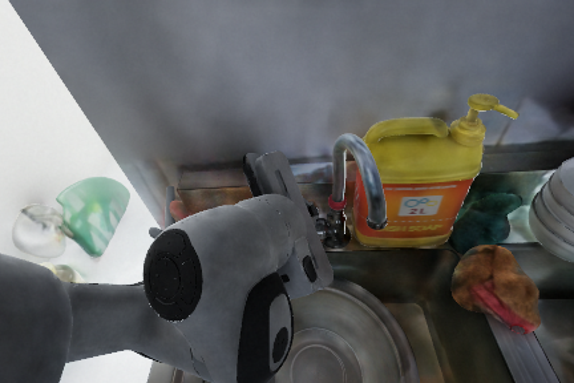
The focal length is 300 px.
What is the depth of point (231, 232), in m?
0.255
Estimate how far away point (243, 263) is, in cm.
25.3
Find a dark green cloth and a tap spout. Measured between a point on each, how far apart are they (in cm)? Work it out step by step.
Dark green cloth: at (493, 224), depth ≈ 49.1 cm
Tap spout: at (379, 224), depth ≈ 31.9 cm
Offset in the image plane ≈ 25.2 cm
Depth offset = 49.1 - 31.9 = 17.2 cm
Total distance = √(offset in the image plane² + depth offset²) = √(25.2² + 17.2²) = 30.5 cm
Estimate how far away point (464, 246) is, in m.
0.495
